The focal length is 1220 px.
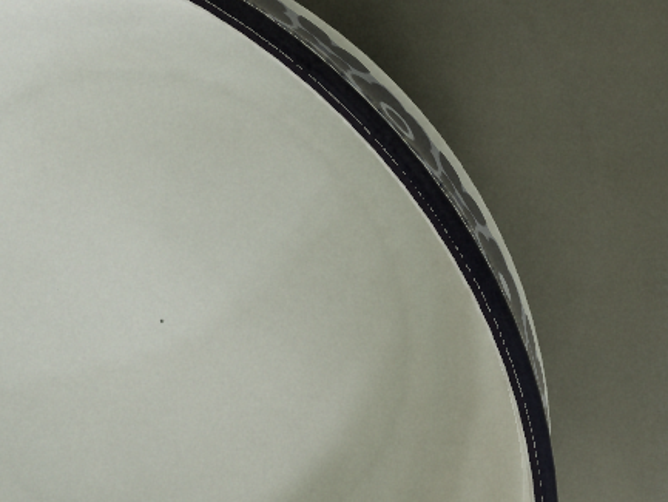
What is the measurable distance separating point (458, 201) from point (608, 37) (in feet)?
0.197

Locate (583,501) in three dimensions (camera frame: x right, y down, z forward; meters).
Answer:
(0.046, 0.046, 0.219)

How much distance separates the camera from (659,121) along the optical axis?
0.635 ft

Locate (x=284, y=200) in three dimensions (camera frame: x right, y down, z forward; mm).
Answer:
(-8, -9, 209)

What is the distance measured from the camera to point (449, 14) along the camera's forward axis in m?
0.197

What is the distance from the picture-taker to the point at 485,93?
0.656 ft

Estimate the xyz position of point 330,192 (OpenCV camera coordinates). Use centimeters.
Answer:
(0.0, -1.0, 20.5)

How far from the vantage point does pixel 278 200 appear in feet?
0.686

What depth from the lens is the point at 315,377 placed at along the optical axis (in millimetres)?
219

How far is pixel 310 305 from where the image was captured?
8.43 inches

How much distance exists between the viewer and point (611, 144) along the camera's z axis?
0.197m

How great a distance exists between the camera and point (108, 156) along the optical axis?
21.5cm

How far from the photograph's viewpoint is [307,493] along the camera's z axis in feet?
0.739
